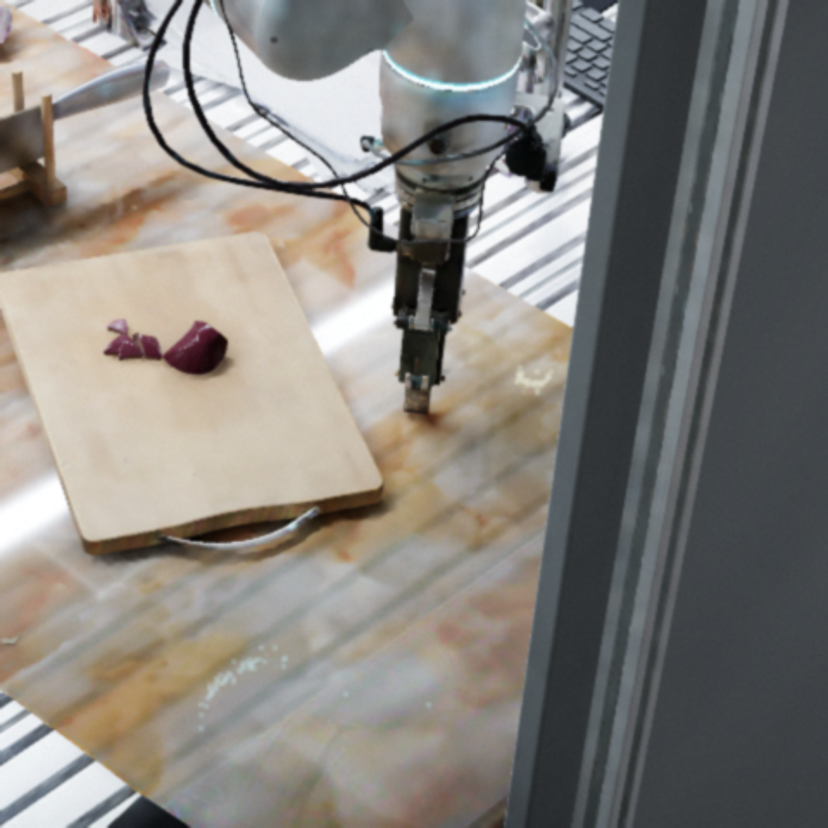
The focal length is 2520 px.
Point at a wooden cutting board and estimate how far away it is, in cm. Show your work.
Location: (163, 463)
Opposite edges: (45, 438), (318, 345)
Apparent size = sqrt((318 - 45)**2 + (438 - 345)**2) = 288 px
Physical size ~ 23.9 cm
Depth = focal length * physical size / apparent size = 2520 * 23.9 / 288 = 209.1 cm
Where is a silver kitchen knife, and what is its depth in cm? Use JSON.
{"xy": [104, 83], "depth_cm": 214.3}
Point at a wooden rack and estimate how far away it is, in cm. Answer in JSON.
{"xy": [31, 173], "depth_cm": 217.0}
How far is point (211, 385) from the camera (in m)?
1.98
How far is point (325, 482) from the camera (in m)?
1.91
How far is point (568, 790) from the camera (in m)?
1.68
